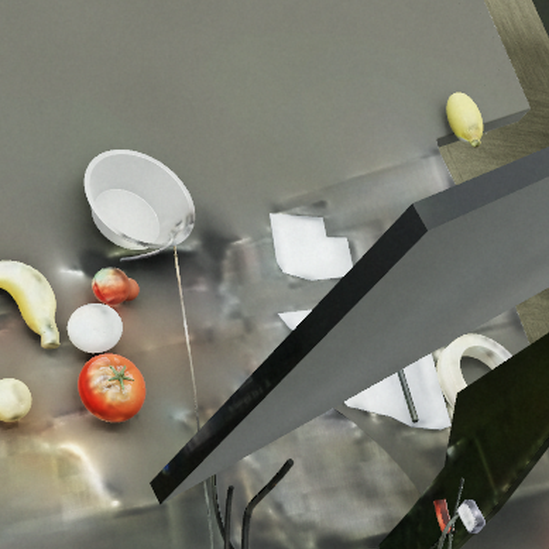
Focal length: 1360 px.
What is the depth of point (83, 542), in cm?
112.8
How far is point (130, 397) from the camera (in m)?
1.18
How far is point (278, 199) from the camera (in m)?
1.47
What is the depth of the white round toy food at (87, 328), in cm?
120.9
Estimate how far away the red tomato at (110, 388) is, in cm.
116.0
